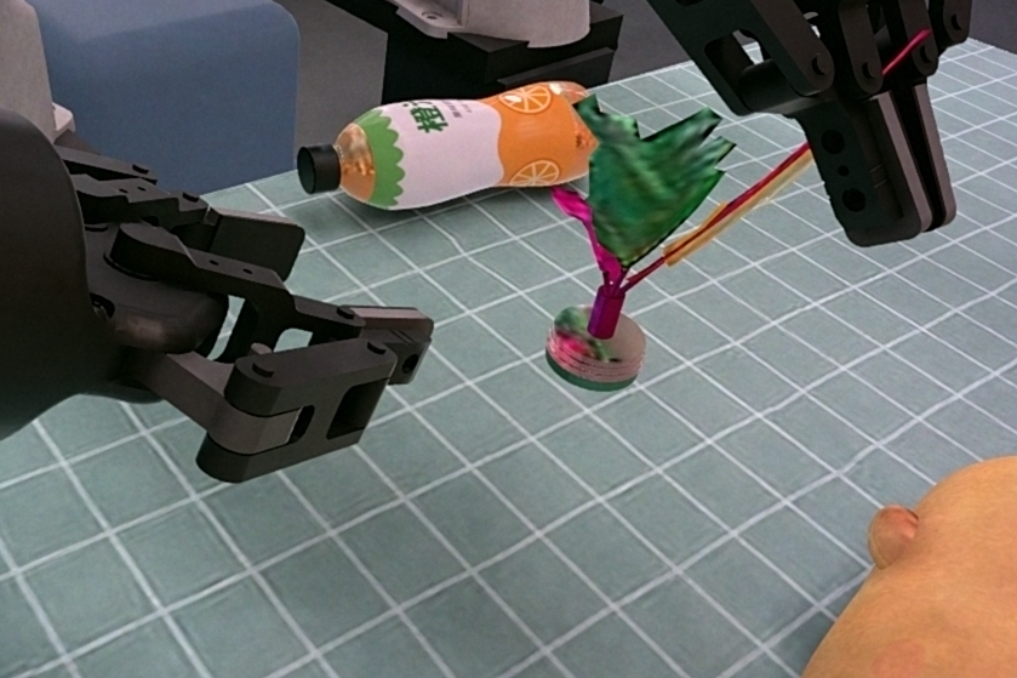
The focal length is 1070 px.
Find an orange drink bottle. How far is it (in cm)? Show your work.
Location: (422, 135)
Endpoints: (459, 100), (473, 191)
Size in the image = √((473 − 459)² + (191 − 100)²) = 92 px
Actual size ≈ 5.6 cm
Depth = focal length × actual size / size in the image = 1070 × 5.6 / 92 = 65.1 cm
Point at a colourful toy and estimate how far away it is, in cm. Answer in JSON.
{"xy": [621, 201], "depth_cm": 32.0}
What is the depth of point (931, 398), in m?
0.573
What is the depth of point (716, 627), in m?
0.434
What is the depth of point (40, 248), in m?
0.206
